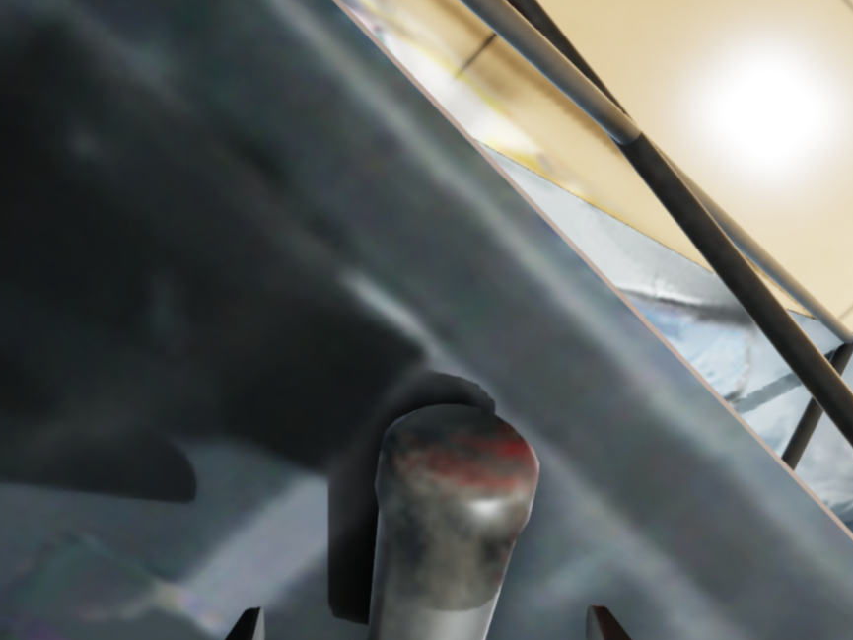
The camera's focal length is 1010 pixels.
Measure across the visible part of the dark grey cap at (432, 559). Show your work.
True size ≈ 1.6 cm
Edges: (375, 547), (504, 575)
Apparent size = √((504 - 375)² + (575 - 547)²) = 132 px
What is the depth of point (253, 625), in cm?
10.8
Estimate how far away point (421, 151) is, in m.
0.116
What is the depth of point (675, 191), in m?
0.359
